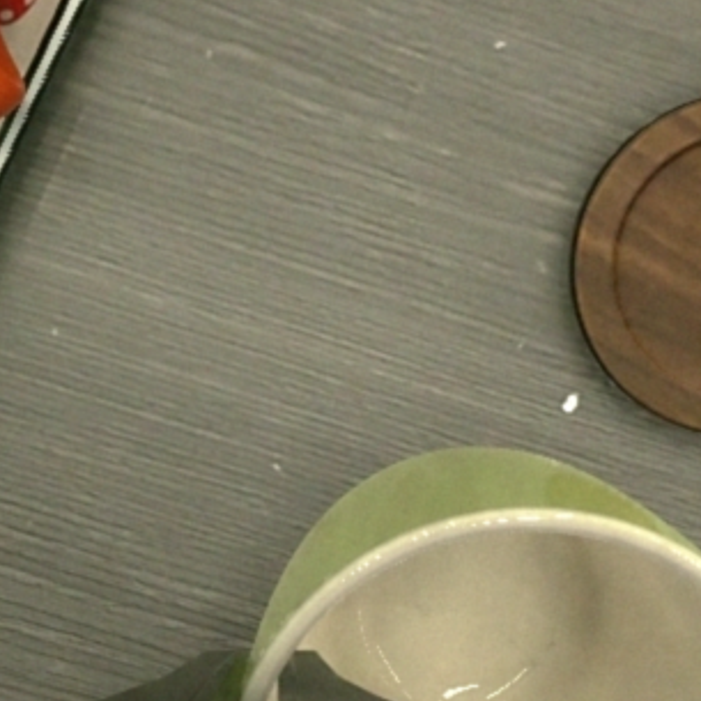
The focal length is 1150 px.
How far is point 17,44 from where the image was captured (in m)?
0.294

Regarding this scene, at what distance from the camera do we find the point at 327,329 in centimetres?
31.2

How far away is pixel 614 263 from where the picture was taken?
11.95 inches

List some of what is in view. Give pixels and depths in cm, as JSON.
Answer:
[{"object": "dark walnut wood coaster", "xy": [672, 274], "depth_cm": 30.5}]

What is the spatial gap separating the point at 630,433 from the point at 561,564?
0.080 metres

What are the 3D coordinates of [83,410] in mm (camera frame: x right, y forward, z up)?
(-73, 312, -16)

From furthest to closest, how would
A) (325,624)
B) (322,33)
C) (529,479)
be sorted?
(322,33) > (325,624) > (529,479)

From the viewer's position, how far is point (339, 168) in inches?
12.13

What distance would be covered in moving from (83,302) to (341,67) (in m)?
0.093

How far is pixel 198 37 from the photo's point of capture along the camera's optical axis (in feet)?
0.999

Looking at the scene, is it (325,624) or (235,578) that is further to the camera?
(235,578)

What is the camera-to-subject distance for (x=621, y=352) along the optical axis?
0.305 metres

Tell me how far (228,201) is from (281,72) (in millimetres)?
36

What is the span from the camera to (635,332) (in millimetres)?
306

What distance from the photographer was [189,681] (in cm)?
15.1

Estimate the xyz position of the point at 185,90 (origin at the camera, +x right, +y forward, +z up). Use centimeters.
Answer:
(-4.4, 30.6, 6.8)

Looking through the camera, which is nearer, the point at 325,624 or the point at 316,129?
the point at 325,624

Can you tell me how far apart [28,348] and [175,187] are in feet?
0.194
